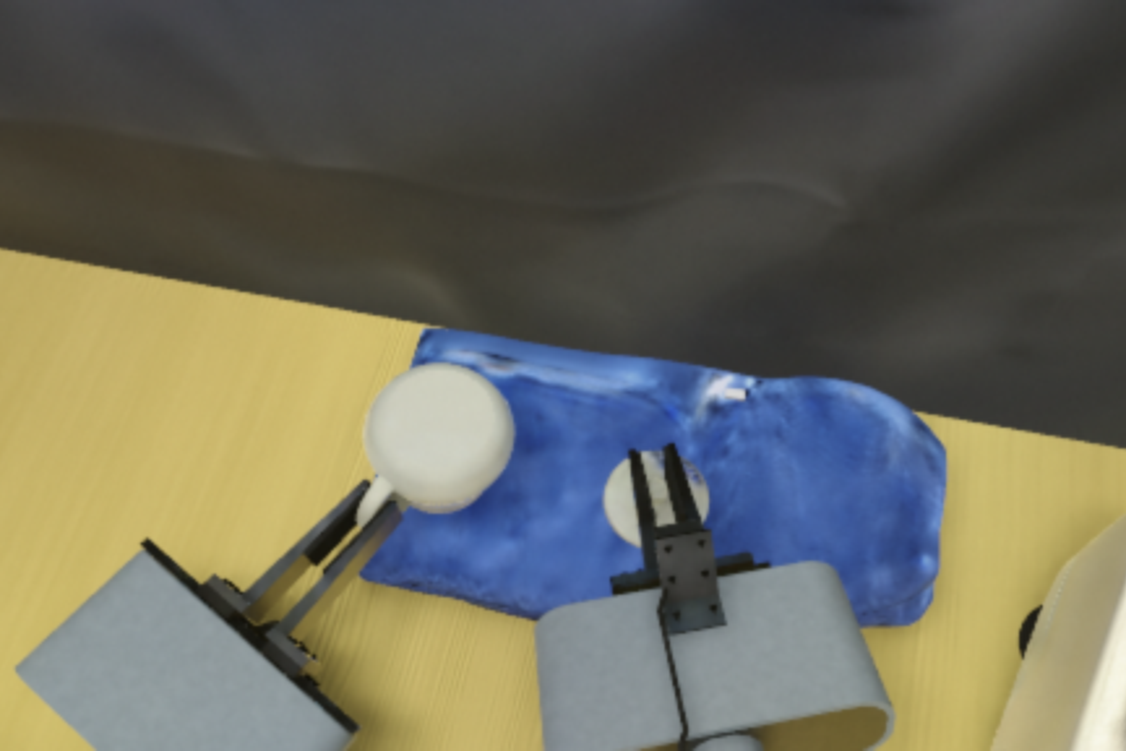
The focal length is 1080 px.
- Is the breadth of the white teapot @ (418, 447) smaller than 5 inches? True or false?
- true
